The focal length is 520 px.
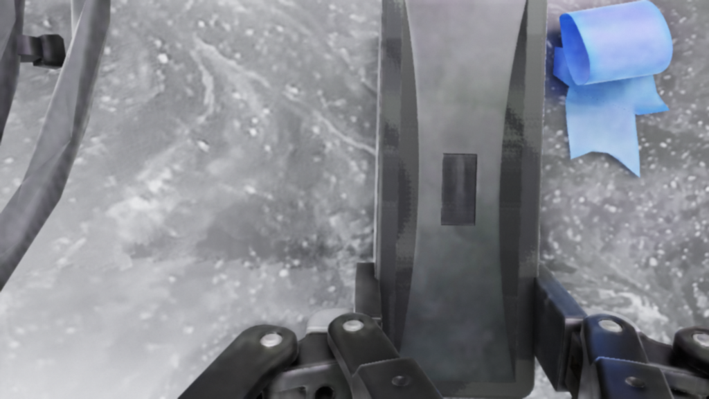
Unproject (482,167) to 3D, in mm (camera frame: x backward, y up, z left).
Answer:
(-153, 9, -37)

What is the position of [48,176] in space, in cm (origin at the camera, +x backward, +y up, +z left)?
(-7.1, 0.3, 4.1)

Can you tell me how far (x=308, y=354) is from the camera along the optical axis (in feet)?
0.398

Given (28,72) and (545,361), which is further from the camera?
(28,72)

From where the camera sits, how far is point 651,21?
161mm

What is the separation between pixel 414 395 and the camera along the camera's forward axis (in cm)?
9.1

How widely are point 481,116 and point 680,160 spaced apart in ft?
0.285

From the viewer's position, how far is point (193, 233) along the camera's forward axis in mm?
188

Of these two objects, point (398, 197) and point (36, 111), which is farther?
point (36, 111)

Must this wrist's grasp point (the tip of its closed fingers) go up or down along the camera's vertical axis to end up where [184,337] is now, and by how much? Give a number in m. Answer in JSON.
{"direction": "down", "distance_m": 0.021}

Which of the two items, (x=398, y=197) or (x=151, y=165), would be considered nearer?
(x=398, y=197)

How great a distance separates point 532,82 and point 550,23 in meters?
0.050

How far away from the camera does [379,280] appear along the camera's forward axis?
15.3 centimetres

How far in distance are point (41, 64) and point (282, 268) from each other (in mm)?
119

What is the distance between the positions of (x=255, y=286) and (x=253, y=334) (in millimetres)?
71

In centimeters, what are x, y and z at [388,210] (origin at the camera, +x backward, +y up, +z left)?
(-15.2, -0.3, -1.0)

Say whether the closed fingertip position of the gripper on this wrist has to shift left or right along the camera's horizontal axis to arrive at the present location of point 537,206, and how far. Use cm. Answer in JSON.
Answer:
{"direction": "right", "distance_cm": 2.3}

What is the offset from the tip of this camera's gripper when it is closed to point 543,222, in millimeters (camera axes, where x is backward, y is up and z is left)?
(-16, 21, -38)

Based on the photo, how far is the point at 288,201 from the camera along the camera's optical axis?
188 millimetres

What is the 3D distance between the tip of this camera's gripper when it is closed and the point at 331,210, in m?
0.049

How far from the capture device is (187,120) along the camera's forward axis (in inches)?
7.42

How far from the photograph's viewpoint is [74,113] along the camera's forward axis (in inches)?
2.94

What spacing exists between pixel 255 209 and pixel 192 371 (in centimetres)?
6.3

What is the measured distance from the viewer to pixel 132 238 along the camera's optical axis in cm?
18.9
